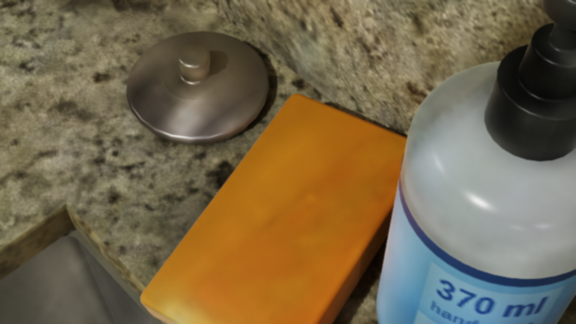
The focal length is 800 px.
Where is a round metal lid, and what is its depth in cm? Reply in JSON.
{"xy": [204, 93], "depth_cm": 37.3}
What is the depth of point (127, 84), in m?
0.385
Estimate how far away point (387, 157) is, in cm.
33.5
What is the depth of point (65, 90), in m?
0.393
